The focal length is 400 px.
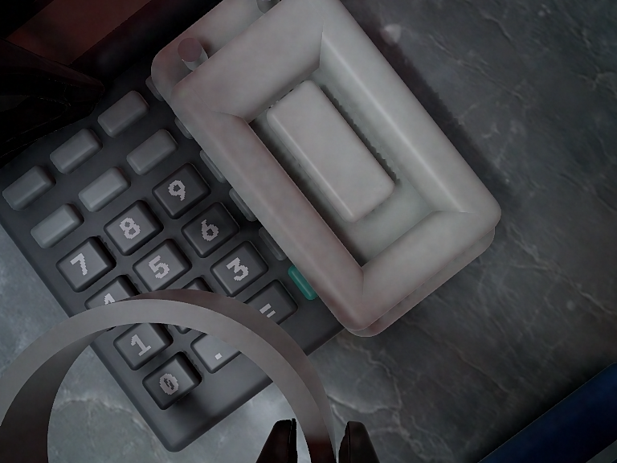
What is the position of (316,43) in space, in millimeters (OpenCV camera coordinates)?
(2, -53, 111)

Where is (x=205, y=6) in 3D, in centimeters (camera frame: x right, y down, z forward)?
(-3.7, -8.1, 14.3)

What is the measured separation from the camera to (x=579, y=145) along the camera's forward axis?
0.498ft

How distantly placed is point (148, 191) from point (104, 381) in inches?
3.11

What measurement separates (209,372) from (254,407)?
2.8 cm

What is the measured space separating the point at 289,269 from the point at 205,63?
71 mm

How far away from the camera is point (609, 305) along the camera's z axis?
152 millimetres

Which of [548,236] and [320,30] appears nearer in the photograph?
[320,30]

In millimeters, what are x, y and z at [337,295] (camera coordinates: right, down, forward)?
(8, 18, 111)

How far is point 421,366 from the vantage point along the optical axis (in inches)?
6.06

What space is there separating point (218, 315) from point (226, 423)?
9.3cm

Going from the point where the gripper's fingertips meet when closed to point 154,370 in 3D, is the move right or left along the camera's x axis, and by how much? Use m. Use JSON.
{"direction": "left", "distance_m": 0.057}

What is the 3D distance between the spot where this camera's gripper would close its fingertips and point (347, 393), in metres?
0.067

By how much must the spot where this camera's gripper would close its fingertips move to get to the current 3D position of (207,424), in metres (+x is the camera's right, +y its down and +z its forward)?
(-0.039, 0.021, 0.054)

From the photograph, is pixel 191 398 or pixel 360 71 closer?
pixel 360 71

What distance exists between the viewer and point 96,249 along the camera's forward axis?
142 mm

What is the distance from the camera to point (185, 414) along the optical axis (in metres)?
0.144

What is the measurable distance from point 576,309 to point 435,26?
0.398ft

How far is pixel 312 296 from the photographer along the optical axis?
139mm

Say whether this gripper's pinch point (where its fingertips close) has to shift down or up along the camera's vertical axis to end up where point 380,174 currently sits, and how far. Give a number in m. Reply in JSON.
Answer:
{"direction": "up", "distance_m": 0.065}

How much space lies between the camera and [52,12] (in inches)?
5.38

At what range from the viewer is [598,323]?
0.498ft

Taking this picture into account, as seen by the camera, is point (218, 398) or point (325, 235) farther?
point (218, 398)

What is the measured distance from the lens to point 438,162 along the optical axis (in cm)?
11.1

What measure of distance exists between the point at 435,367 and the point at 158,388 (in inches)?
4.06
